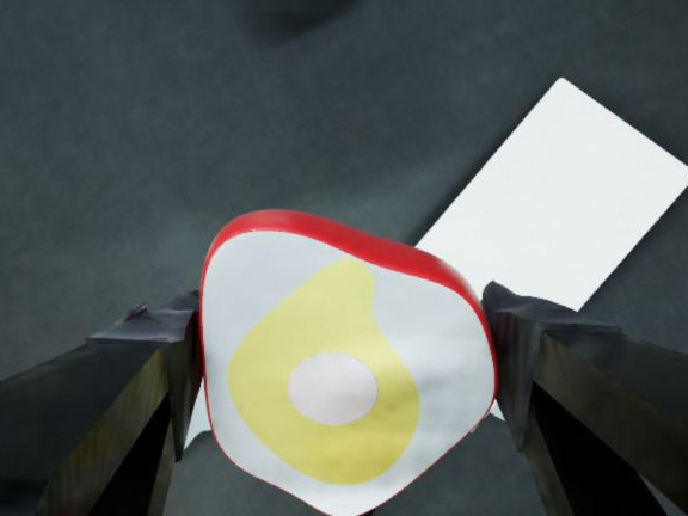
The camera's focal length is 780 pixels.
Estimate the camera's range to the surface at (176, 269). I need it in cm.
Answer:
Roughly 25.2 centimeters.
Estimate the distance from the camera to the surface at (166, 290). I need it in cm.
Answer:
Roughly 25.2 centimeters.
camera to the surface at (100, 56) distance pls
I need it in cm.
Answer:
Roughly 24.5 centimeters.
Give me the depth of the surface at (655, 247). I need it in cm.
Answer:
Roughly 26.1 centimeters.
